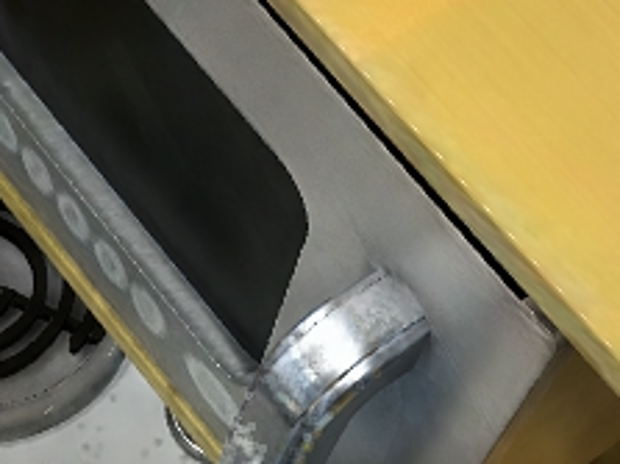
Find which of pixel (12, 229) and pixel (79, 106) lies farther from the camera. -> Pixel (12, 229) is more distant.
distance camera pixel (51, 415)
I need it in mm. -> Around 757mm.
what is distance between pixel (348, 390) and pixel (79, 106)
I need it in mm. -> Looks like 147mm.
